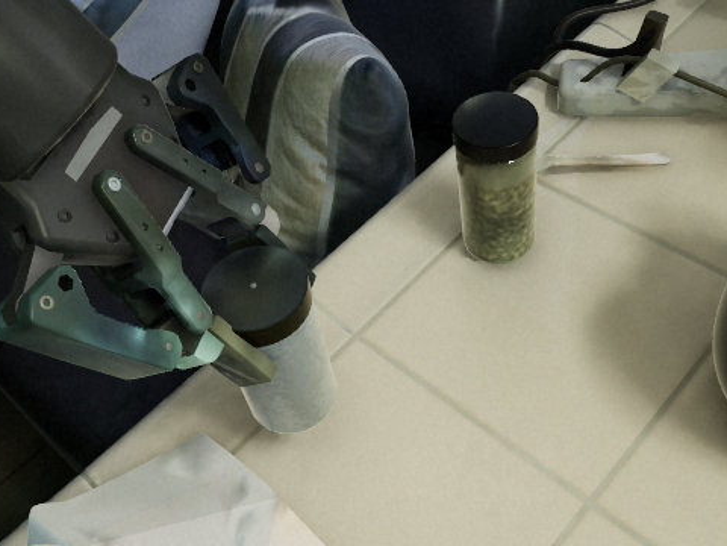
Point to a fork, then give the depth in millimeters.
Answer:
(550, 161), 508 millimeters

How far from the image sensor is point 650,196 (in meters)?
0.498

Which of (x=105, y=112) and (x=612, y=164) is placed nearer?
(x=105, y=112)

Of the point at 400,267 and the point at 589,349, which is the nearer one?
the point at 589,349

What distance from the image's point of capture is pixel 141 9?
4.056ft

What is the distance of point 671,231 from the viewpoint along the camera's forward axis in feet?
1.572

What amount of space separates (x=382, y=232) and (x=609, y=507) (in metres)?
0.206

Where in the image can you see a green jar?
[489, 196]

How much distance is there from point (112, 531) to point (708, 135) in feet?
1.372

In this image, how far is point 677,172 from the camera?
50.8 centimetres

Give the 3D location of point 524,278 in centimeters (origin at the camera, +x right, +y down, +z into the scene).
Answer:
(9.2, 0.3, 47.3)

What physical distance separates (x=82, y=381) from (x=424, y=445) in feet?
2.602

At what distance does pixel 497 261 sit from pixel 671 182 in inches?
4.85

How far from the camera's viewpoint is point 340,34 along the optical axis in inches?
33.08

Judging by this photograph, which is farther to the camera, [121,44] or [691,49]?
[121,44]

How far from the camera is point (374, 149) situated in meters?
0.813

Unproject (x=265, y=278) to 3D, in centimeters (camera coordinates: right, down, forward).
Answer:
(-3.9, 0.2, 33.6)

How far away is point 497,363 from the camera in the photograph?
1.442ft

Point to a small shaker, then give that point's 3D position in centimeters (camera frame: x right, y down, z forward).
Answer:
[285,410], at (-3.5, 6.1, 36.9)

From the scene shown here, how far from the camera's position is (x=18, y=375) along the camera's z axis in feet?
3.662
